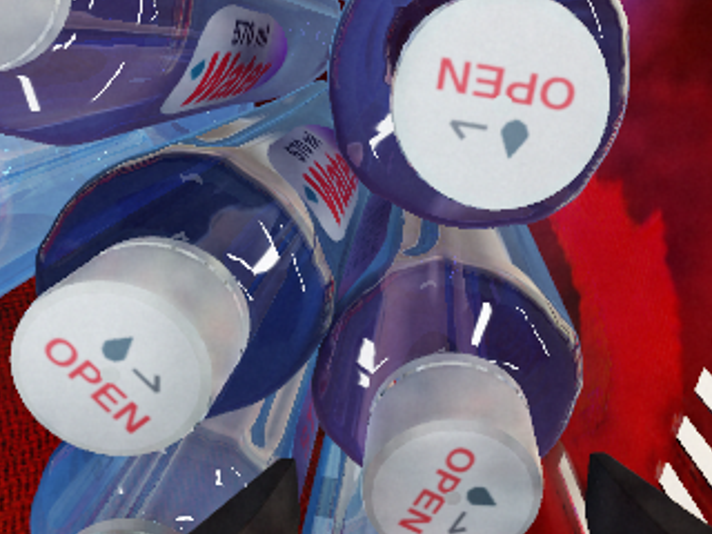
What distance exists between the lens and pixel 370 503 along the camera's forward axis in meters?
0.11

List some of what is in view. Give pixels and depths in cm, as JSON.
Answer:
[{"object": "water bottle", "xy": [443, 96], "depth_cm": 7.8}]

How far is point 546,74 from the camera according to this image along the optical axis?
0.08 metres

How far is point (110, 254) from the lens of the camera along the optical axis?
0.347 feet

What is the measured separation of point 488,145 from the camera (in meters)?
0.08

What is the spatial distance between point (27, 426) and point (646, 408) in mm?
218

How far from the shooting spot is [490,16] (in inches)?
2.90

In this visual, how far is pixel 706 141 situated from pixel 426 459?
4.46 inches

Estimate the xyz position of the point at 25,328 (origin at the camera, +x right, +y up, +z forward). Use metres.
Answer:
(-0.049, -0.008, 0.099)

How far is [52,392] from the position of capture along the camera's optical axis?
0.10m

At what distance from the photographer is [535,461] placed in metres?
0.10

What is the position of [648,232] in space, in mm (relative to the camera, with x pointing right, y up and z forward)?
(90, 11, 168)

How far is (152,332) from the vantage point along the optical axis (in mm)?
97

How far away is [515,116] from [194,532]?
0.227ft
